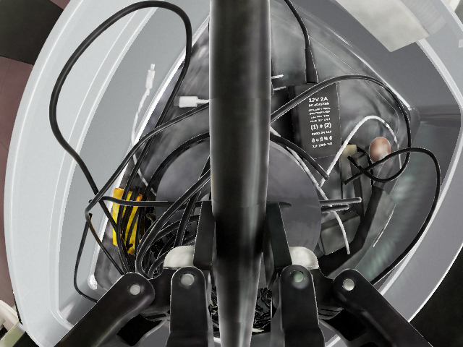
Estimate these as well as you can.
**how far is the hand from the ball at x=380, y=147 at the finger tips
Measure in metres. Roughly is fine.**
0.20

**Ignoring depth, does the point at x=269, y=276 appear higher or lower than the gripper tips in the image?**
lower

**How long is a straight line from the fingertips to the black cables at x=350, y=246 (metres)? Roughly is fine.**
0.22

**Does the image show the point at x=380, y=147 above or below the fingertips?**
above

